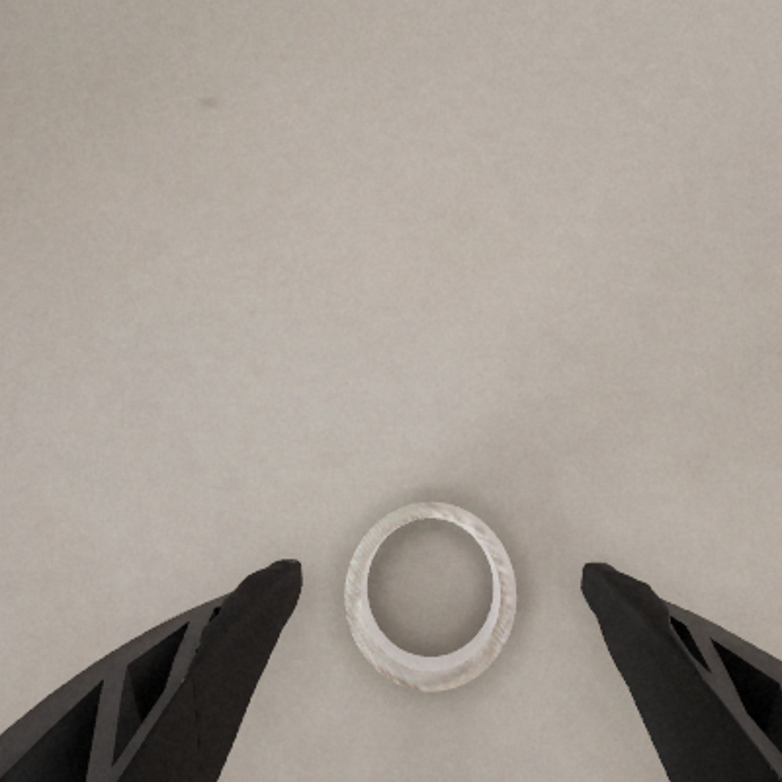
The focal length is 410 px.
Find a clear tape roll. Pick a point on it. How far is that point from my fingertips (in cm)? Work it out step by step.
Where the fingertips would meet: at (432, 593), depth ≈ 10.1 cm
Clear tape roll: at (495, 632), depth ≈ 10.5 cm
Ahead = object depth − fingertip depth = 10.5 − 10.1 = 0.4 cm
Right of the fingertips ≈ 1.6 cm
Down from the fingertips ≈ 1.2 cm
Distance = √(ahead² + right² + down²) = √(0.4² + 1.6² + 1.2²) = 2.0 cm
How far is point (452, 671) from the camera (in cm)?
10.2
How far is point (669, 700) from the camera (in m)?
0.068
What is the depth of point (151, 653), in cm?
6.7
